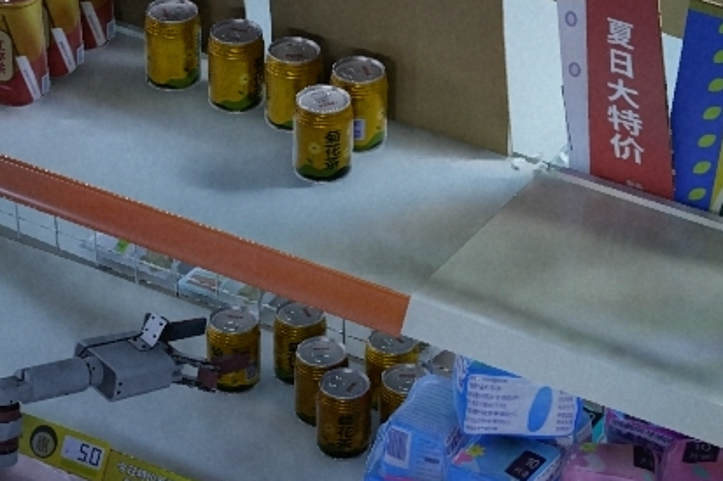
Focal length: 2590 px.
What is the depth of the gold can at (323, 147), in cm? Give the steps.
Physical span: about 10.6 cm
Opposite edges: (323, 85), (323, 183)
Span in pixels = 183 - 85 = 98 px
Distance = focal length * physical span / span in pixels = 2590 * 10.6 / 98 = 280.1 cm
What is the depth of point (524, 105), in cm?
296.2
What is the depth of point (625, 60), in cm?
268.3
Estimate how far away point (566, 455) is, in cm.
279.0
